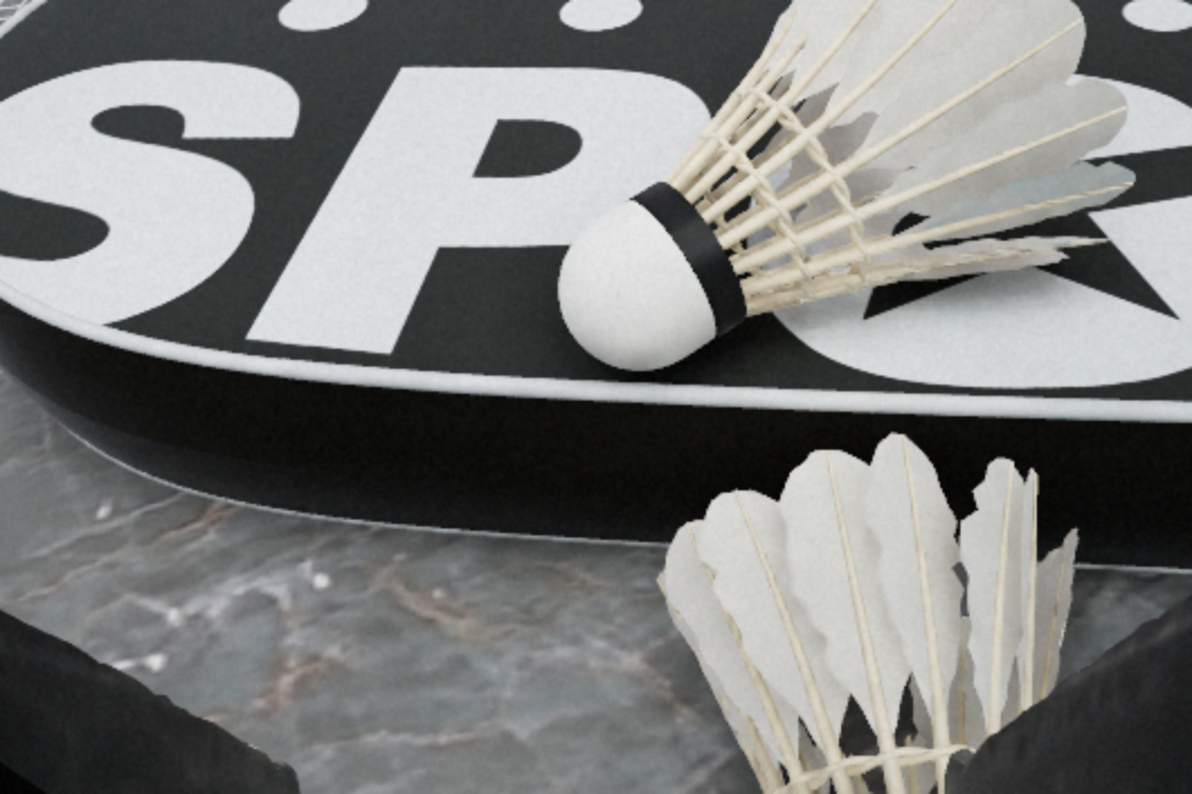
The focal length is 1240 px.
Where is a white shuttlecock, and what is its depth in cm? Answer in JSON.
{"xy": [765, 567], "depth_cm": 17.1}
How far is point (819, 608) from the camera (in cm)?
16.5
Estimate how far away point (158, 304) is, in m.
0.229
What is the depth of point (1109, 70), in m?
0.264
